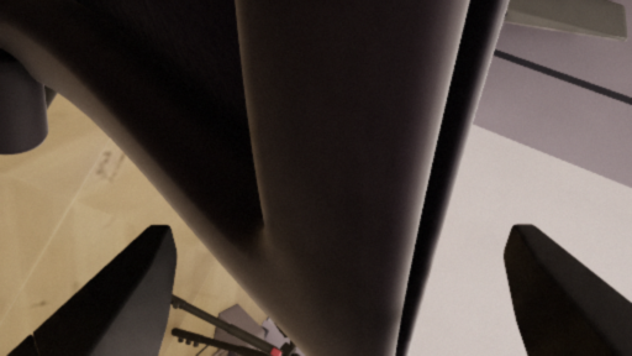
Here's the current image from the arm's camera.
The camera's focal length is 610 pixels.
(1) Would a 30 millimeters advance of the TCP along its approach vector fall short of the spot at [164, 105]?
Solution: Yes
(2) From the jaws, how far left or right is the spot at [142, 89]?
Solution: Left 58 millimeters
(3) sideways move needed to align with the spot at [77, 46]?
Solution: Left 85 millimeters
(4) Could you work out how far sideways the hand must move to line up with the spot at [164, 105]?
Solution: Left 50 millimeters
(5) Forward distance along the approach axis, fingertips to the spot at [77, 46]?
Solution: About 95 millimeters
(6) How far forward must the end effector still travel before its fingertips come level with the spot at [142, 89]?
Solution: About 69 millimeters
